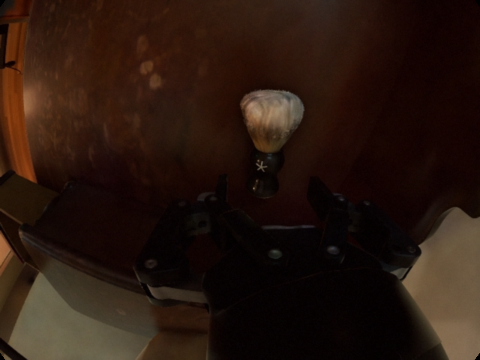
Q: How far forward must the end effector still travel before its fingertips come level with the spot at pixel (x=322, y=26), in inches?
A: 1.1 inches
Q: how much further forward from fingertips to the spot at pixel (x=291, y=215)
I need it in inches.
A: 2.3 inches
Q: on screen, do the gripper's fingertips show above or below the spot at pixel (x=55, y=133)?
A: below
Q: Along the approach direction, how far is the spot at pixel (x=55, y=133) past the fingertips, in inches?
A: 1.5 inches
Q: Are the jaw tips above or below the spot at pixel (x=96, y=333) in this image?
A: above
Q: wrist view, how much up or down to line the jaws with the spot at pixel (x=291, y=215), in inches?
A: down: 3.0 inches
